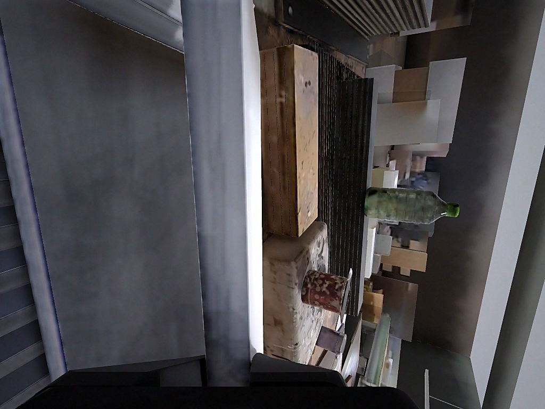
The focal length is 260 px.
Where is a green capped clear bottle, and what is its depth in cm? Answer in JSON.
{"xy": [389, 202], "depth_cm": 62.4}
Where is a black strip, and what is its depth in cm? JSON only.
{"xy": [366, 179], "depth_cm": 65.9}
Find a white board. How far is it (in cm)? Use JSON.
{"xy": [207, 23], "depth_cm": 6.1}
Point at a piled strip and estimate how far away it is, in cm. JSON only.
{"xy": [423, 6], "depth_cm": 67.6}
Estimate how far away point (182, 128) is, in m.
0.156
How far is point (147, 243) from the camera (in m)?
0.139
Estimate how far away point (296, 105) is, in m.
0.433
